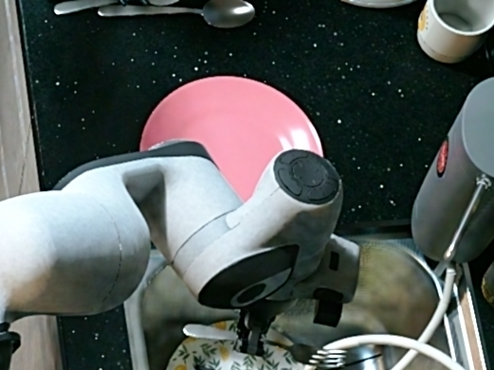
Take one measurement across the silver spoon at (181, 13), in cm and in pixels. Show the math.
Physical size ~ 19.8 cm
Edges: (98, 13), (255, 13)
Size in the image = 255 - 98 = 157 px
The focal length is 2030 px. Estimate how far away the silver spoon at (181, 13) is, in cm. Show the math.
Distance from the camera = focal length * physical size / size in the image = 2030 * 19.8 / 157 = 256.0 cm
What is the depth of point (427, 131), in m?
2.531
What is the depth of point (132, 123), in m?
2.497
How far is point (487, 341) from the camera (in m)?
2.429
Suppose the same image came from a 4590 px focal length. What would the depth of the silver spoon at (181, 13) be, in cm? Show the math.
Distance from the camera = focal length * physical size / size in the image = 4590 * 19.8 / 157 = 578.9 cm
